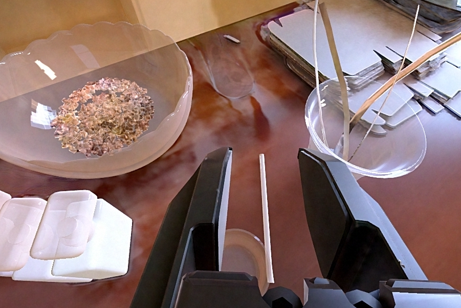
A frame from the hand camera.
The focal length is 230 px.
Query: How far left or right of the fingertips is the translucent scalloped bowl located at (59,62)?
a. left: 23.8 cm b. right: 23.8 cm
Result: a.
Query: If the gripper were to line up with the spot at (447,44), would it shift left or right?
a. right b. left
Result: a.
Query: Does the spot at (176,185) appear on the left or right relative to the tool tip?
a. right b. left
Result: b.
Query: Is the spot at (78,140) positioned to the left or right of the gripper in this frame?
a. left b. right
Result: a.
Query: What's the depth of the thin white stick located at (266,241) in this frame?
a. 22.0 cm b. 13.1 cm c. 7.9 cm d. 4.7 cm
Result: a.
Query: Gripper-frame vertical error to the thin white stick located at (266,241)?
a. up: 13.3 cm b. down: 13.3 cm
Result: b.
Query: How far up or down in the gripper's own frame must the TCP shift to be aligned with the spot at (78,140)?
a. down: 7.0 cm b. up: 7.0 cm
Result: a.
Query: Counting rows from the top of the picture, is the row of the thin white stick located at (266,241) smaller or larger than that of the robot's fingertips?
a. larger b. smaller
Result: a.
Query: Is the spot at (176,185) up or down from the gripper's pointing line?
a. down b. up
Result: a.
